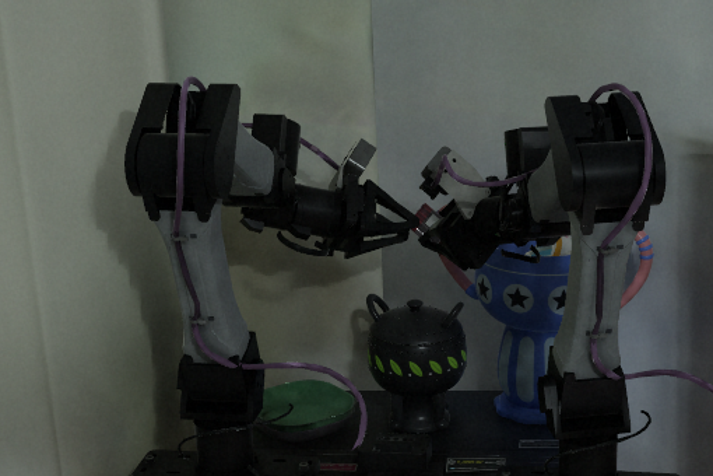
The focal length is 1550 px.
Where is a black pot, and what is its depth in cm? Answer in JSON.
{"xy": [400, 373], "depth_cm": 197.3}
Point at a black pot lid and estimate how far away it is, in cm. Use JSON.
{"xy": [438, 329], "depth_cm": 197.4}
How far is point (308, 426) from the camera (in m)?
1.982
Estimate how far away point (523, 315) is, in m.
1.975
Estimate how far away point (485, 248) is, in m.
1.848
